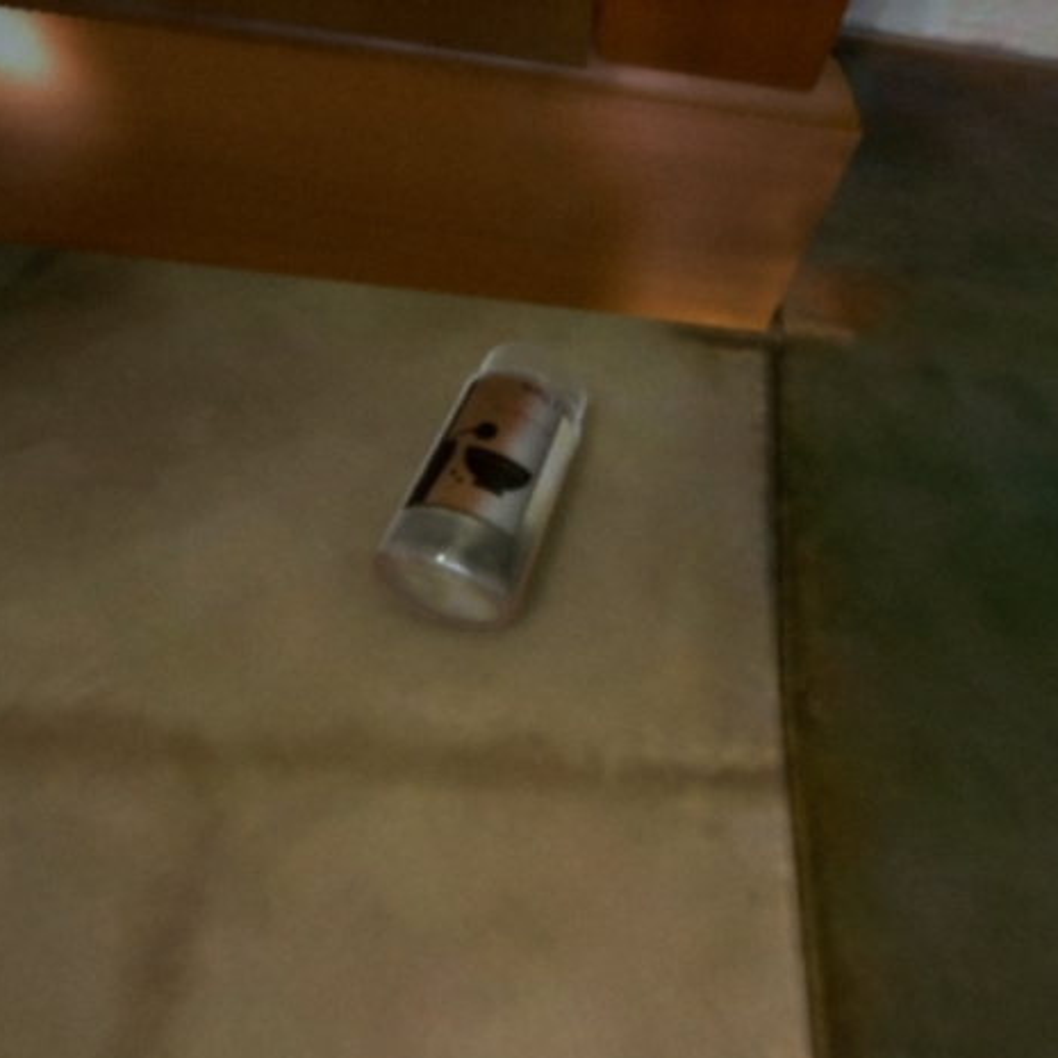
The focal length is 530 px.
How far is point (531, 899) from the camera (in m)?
0.135
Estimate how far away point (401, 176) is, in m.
0.207
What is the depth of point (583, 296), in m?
0.248
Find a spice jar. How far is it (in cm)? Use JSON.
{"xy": [465, 538], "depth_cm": 13.7}
